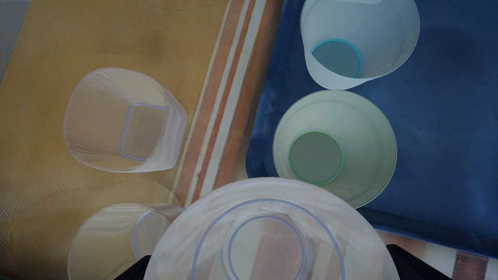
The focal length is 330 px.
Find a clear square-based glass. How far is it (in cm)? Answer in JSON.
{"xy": [98, 111], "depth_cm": 24.1}
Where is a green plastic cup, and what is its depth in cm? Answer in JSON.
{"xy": [354, 147], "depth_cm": 24.9}
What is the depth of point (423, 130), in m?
0.270
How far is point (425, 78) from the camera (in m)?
0.275
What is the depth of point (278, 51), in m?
0.274
